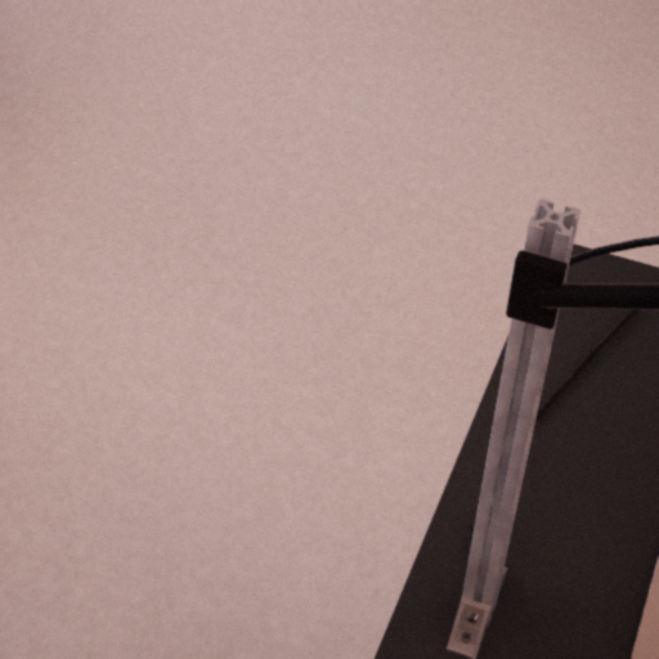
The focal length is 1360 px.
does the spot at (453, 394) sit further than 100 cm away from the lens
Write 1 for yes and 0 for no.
1
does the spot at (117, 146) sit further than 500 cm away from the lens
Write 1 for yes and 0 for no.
0
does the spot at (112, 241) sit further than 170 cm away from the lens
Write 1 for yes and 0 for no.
1
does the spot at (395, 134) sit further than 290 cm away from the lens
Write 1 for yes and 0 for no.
0
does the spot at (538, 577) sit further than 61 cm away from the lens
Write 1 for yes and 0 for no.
1
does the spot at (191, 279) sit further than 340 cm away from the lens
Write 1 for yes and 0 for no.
0
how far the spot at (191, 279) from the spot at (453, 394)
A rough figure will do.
approx 44 cm
